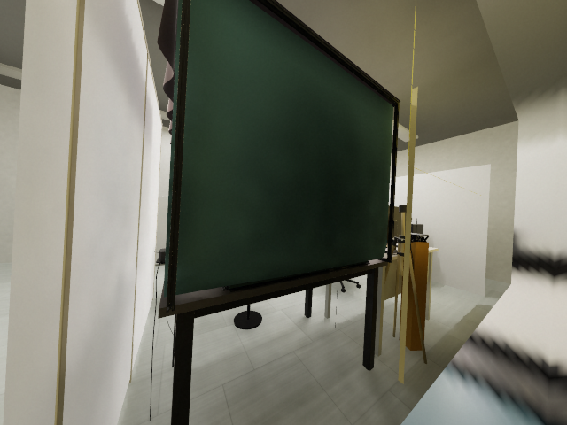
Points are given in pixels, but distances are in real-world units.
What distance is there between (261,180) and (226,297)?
42.9 cm

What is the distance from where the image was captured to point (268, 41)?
64.5cm

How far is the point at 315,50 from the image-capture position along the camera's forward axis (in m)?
0.765

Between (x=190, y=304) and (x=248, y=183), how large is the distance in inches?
16.79

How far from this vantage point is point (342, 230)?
0.893m

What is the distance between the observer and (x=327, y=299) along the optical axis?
1672mm

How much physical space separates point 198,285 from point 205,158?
408 millimetres

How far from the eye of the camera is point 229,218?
1.912ft

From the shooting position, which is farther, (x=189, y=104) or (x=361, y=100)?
(x=361, y=100)

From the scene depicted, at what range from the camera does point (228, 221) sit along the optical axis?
0.582 m

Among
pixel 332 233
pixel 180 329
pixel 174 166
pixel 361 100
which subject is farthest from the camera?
pixel 361 100

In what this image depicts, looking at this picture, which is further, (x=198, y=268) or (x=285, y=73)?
(x=285, y=73)

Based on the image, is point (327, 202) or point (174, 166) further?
point (327, 202)

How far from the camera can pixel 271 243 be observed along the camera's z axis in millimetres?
672

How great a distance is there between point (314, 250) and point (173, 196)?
59.4cm

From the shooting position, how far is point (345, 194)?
2.954 ft

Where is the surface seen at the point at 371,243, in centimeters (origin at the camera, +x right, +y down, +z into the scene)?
(54.0, 18.7, 103.9)

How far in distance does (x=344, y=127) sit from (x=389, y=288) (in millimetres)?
1235

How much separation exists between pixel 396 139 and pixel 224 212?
3.807 ft

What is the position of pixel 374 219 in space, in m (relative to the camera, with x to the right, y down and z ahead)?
(0.559, 0.041, 1.046)

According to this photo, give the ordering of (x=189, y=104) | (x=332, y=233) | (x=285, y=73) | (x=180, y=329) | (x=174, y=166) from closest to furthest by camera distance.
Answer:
(x=174, y=166), (x=189, y=104), (x=180, y=329), (x=285, y=73), (x=332, y=233)

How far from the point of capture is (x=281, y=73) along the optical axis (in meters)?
0.676

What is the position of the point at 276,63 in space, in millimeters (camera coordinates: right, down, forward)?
(-26, -585, 665)
